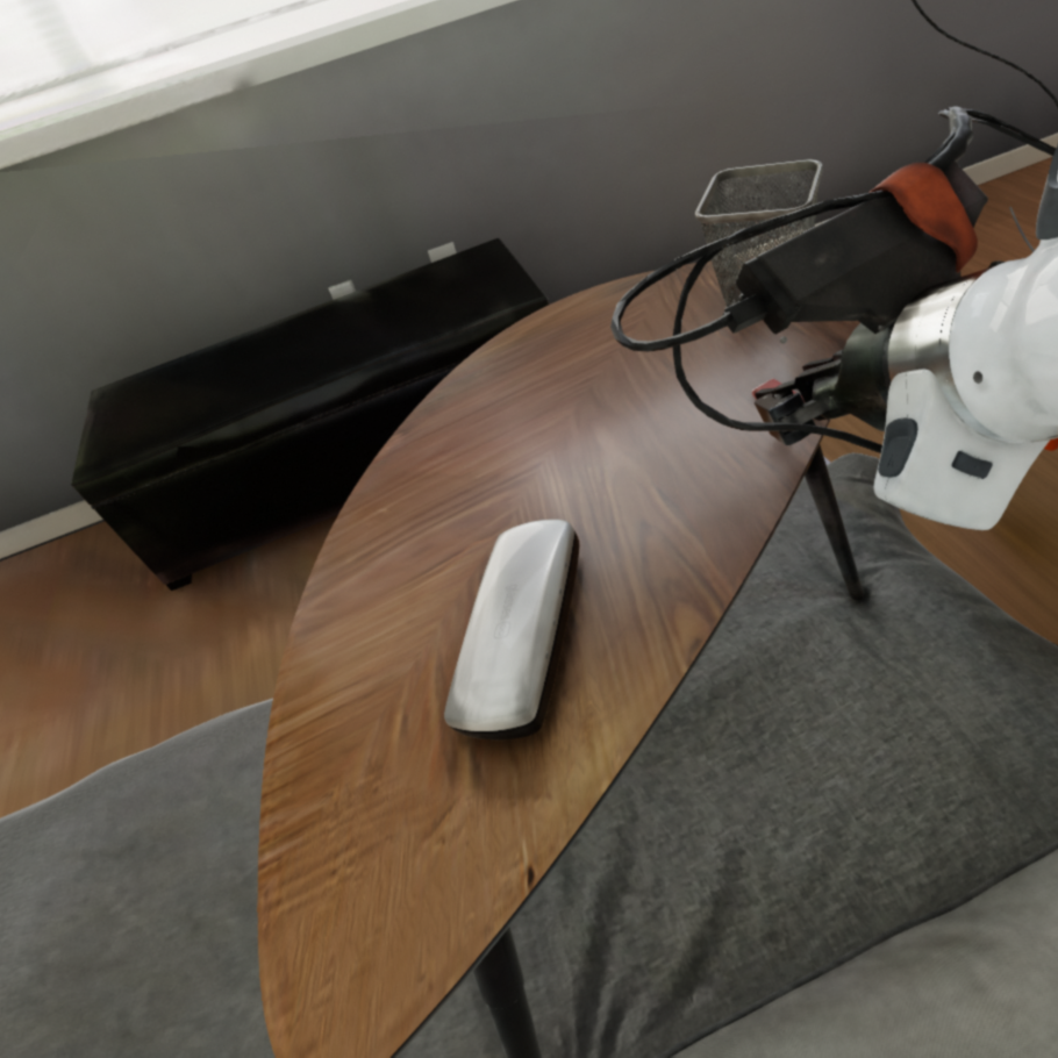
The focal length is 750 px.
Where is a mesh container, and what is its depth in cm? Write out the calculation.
Location: (816, 166)
Opposite edges: (695, 215), (822, 167)
Size in the image = √((822 - 695)² + (215 - 167)²) = 136 px
Actual size ≈ 12.0 cm
Depth = focal length · actual size / size in the image = 750 · 12.0 / 136 = 66.2 cm
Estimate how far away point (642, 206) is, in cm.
236.9
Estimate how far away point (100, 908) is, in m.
0.925
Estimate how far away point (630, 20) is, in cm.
203.6
